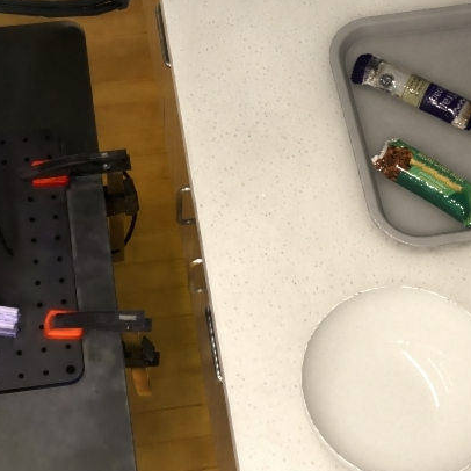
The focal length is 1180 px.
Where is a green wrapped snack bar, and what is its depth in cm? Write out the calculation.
Location: (443, 182)
Endpoints: (421, 198), (442, 164)
Size in the image = sqrt((442 - 421)^2 + (198 - 164)^2) = 40 px
True size ≈ 4.3 cm
Distance = focal length * true size / size in the image = 1180 * 4.3 / 40 = 126.8 cm
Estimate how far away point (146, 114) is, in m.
2.345
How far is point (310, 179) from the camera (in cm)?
132.5
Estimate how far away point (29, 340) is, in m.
1.232
